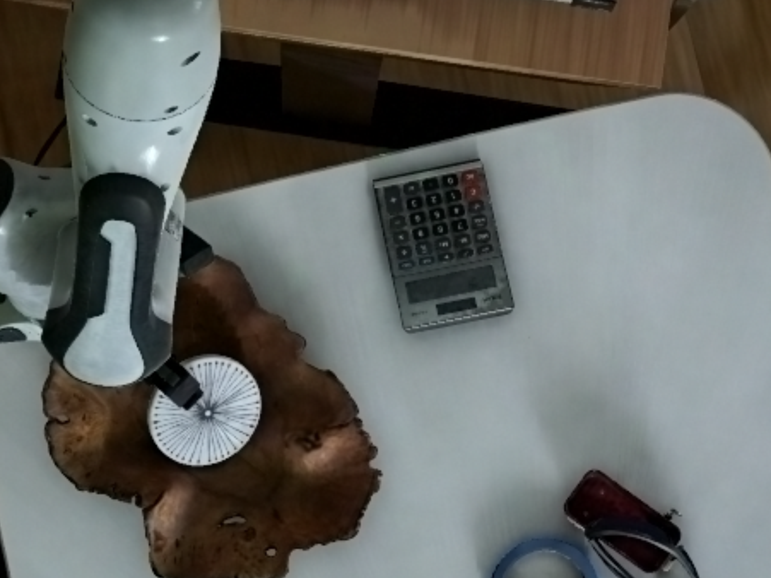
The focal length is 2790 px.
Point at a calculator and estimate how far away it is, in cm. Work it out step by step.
Position in the image: (429, 226)
Edge pixels: (427, 169), (459, 323)
Apparent size = √((459 - 427)² + (323 - 169)²) = 157 px
Actual size ≈ 14.6 cm
Depth = focal length · actual size / apparent size = 2790 · 14.6 / 157 = 259.5 cm
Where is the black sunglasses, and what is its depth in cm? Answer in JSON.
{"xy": [617, 527], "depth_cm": 243.4}
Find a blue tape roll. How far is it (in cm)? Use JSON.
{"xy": [500, 570], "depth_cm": 246.5}
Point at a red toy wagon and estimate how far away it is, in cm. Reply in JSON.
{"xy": [602, 488], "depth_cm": 247.7}
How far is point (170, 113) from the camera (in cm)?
194.3
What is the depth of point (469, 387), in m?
2.516
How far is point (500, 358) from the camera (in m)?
2.520
